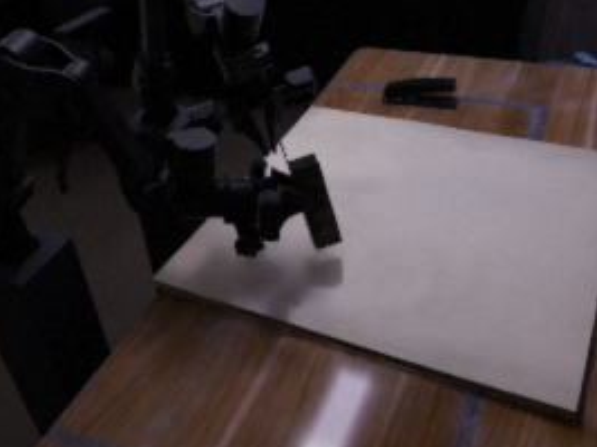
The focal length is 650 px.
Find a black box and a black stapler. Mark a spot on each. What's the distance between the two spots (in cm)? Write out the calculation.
Black box: pixel (302, 166), depth ≈ 95.9 cm
Black stapler: pixel (417, 94), depth ≈ 141.2 cm
Offset in the image plane ≈ 36.3 cm
Depth offset = 141.2 - 95.9 = 45.3 cm
Straight-line distance = √(offset in the image plane² + depth offset²) = √(36.3² + 45.3²) = 58.0 cm
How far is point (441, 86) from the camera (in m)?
1.35
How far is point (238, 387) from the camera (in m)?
0.86
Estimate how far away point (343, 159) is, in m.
1.23
